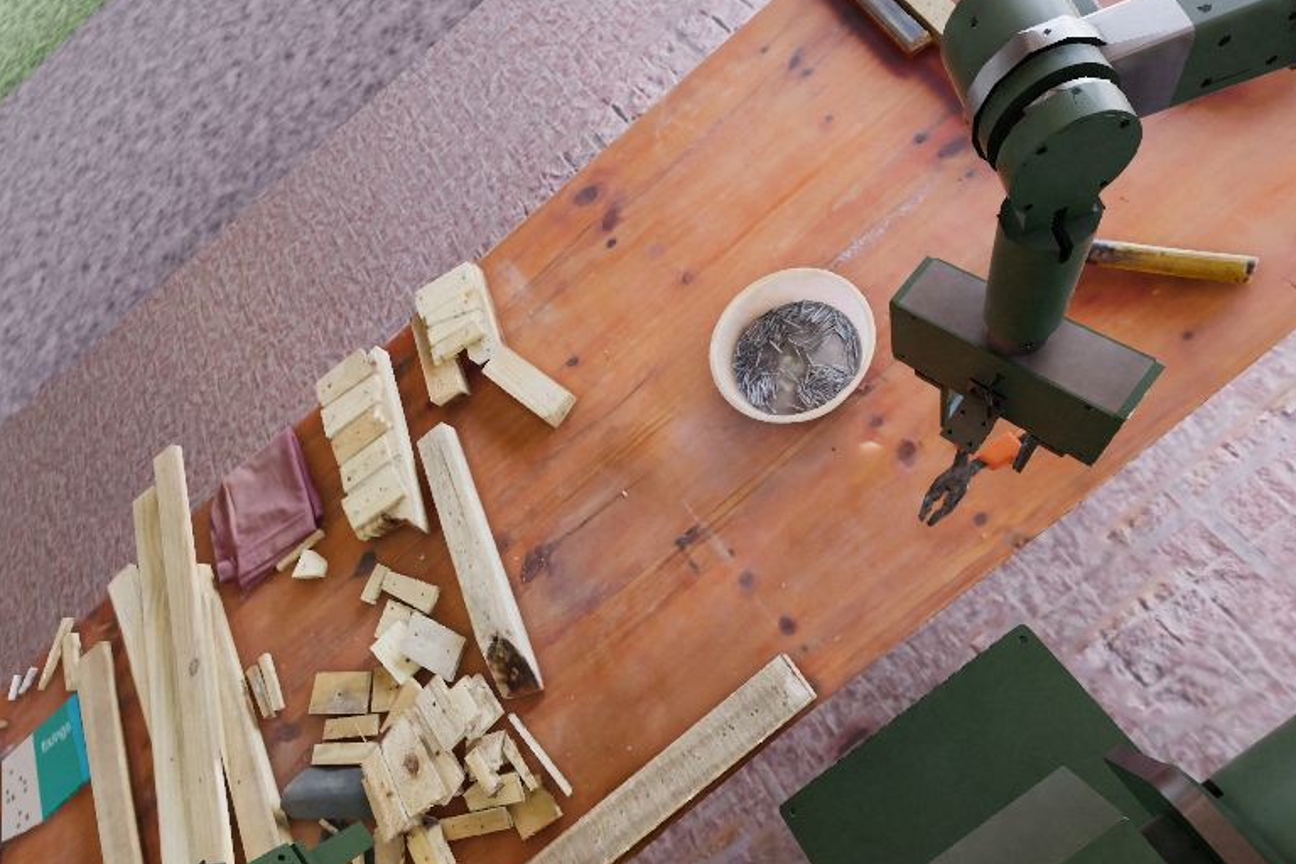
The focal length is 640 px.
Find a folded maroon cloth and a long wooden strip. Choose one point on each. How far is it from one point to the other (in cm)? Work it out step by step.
Folded maroon cloth: at (250, 529), depth ≈ 88.6 cm
Long wooden strip: at (753, 702), depth ≈ 59.6 cm
Offset across the image ≈ 69.5 cm
Depth offset = 88.6 − 59.6 = 29.0 cm
Straight-line distance = √(offset across the image² + depth offset²) = √(69.5² + 29.0²) = 75.3 cm
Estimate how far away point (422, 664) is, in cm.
72.9
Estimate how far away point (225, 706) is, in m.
0.792
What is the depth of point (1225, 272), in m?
0.570
